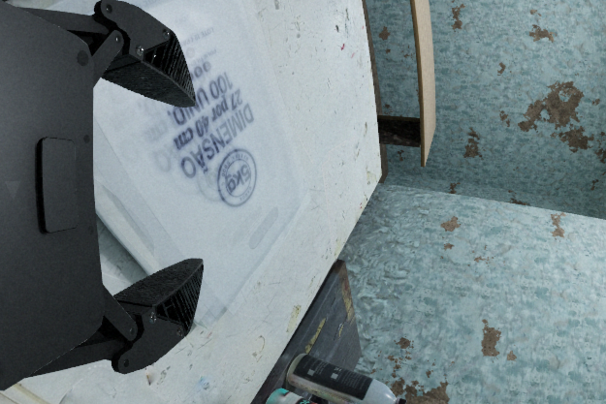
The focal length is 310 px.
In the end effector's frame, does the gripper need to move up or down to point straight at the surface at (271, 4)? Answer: up
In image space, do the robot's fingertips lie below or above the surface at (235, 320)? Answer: above
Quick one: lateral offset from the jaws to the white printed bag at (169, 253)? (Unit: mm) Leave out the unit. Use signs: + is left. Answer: 102
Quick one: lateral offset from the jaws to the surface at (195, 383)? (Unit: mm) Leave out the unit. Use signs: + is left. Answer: 143
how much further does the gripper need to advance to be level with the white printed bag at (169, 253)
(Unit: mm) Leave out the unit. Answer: 111
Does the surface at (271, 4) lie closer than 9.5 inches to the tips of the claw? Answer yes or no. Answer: no
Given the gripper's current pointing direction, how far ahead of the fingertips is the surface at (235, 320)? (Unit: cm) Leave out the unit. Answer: 28.8
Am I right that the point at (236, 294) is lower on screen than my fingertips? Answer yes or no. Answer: yes
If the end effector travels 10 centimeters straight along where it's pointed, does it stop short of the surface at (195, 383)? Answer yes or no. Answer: yes
